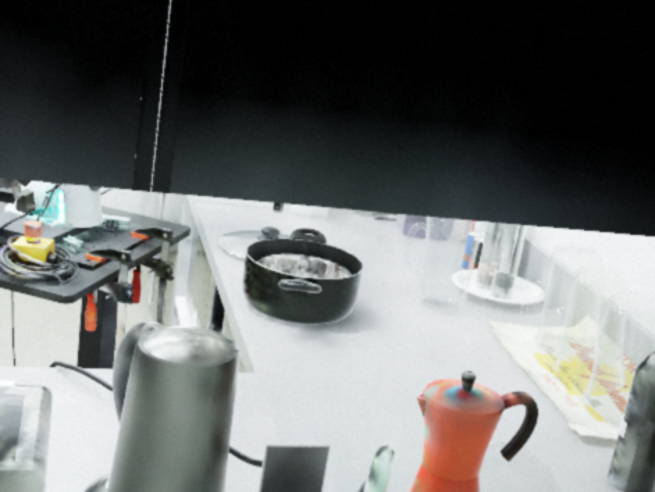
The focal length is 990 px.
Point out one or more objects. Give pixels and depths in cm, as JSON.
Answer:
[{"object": "wine bottle", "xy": [633, 463], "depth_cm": 149.1}, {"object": "steel kettle", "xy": [196, 374], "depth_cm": 112.4}, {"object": "red coffee pot", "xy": [459, 463], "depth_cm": 122.3}]

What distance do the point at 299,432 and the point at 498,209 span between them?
0.682 meters

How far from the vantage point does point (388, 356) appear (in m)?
1.885

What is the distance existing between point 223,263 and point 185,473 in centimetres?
112.4

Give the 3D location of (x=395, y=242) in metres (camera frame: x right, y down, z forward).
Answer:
(0.182, -0.009, 2.618)

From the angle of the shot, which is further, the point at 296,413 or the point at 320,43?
the point at 296,413

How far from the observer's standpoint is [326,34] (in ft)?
2.936

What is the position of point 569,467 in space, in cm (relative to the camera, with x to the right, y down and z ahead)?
(38.8, 35.6, 156.2)

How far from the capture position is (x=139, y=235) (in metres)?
2.426

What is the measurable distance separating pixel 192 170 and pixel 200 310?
1.881 m

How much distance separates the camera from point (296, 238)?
85.70 inches

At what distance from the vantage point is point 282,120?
91.2cm

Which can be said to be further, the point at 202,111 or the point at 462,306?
the point at 462,306

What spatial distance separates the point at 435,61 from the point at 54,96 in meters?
0.345

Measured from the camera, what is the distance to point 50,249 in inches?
85.30

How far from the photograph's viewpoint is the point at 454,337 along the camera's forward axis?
6.661ft

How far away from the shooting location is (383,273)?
2.359 metres

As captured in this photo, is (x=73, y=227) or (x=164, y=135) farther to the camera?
(x=73, y=227)
